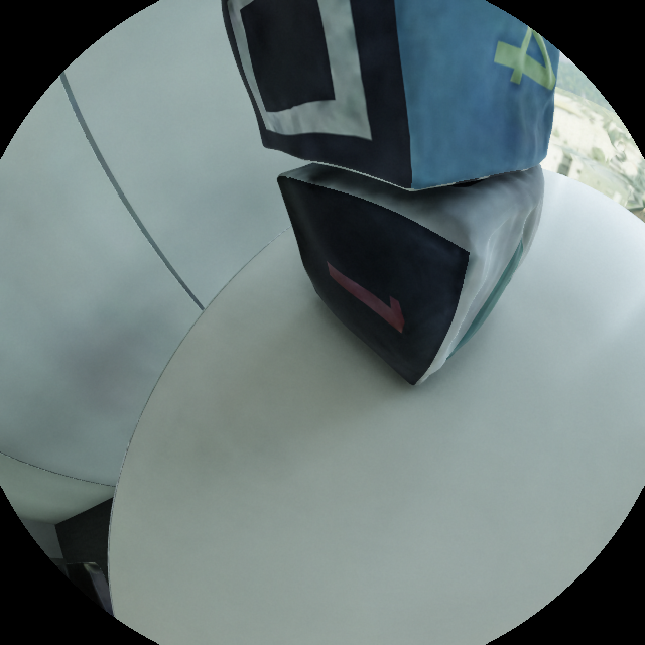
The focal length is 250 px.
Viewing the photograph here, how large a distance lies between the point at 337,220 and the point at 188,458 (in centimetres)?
12.1

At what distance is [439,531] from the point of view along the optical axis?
0.064 metres

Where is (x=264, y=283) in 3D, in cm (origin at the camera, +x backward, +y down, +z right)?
(-15.4, -2.5, -3.7)

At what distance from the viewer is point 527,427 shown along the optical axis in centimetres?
7.8

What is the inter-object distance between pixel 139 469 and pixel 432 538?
0.479 ft

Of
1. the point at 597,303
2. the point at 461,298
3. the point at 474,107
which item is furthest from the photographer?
the point at 597,303

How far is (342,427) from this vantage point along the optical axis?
0.319 feet

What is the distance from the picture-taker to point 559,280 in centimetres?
11.7

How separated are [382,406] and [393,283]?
0.058 meters

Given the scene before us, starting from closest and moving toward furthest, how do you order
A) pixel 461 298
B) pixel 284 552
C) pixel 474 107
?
pixel 474 107 → pixel 461 298 → pixel 284 552

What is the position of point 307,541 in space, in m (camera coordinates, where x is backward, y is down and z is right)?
(-0.071, 0.086, -0.006)

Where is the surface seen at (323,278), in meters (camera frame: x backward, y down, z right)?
(-0.105, -0.019, 0.000)

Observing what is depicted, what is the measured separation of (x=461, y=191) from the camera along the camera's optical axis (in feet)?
0.140

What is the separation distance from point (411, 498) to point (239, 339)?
115 mm

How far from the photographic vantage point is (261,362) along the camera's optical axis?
0.400 ft

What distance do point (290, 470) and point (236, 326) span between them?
0.085 meters

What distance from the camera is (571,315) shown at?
0.101m

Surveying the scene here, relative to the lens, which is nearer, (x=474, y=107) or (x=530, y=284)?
(x=474, y=107)

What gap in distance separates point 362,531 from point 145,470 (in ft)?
0.369

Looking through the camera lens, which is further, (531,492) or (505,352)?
(505,352)

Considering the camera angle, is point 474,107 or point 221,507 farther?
point 221,507

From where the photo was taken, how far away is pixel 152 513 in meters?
0.079

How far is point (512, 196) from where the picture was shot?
42 millimetres
